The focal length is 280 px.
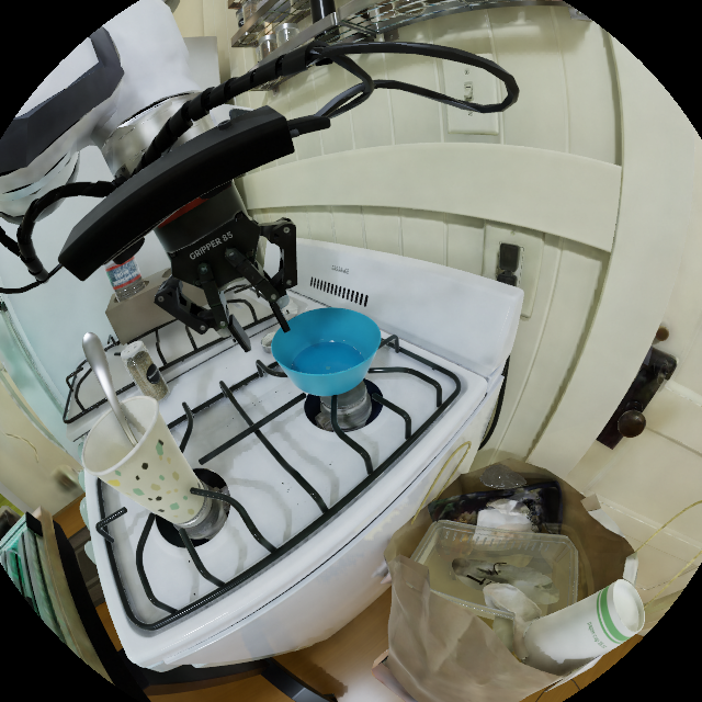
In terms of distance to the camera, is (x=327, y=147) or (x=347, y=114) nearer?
(x=347, y=114)

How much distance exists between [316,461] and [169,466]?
15.6 centimetres

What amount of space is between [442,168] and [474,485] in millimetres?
504

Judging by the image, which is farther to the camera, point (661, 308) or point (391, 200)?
point (391, 200)

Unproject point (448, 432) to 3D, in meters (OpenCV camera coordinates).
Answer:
(0.103, 0.086, 0.278)

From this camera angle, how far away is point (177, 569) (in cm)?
18.1

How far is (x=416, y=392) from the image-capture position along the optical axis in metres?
0.363

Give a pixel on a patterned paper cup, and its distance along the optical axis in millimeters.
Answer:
(140, 467), 159 millimeters

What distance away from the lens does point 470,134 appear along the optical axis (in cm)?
26.3

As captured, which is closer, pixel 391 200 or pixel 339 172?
pixel 391 200

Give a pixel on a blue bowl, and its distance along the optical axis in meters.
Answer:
(346, 342), 0.368 meters

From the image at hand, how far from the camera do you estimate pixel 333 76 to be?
0.321 meters

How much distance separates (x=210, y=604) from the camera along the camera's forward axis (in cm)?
14.4

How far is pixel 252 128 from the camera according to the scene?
0.091 metres

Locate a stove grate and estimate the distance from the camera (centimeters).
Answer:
(142,574), 13.3 centimeters

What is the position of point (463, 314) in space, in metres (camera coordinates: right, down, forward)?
(0.144, -0.047, 0.341)

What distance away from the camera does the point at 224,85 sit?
77 millimetres

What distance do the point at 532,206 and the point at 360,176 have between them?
0.273 metres

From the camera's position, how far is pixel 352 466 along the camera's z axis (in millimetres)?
282

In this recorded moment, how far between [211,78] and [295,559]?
91.1 cm
